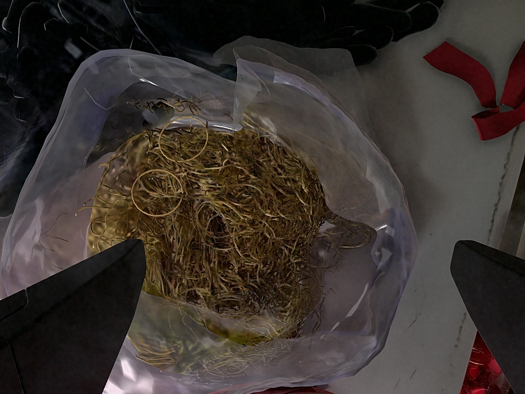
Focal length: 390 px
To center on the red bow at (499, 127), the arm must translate right.
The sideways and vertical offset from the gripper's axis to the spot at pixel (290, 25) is 11 millimeters right and 67 millimeters up.
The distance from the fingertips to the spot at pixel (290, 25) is 224 millimeters.
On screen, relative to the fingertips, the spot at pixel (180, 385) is lower.
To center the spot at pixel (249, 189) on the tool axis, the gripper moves 18 millimeters left and 28 millimeters down.
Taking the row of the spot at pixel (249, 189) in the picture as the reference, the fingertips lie below it.
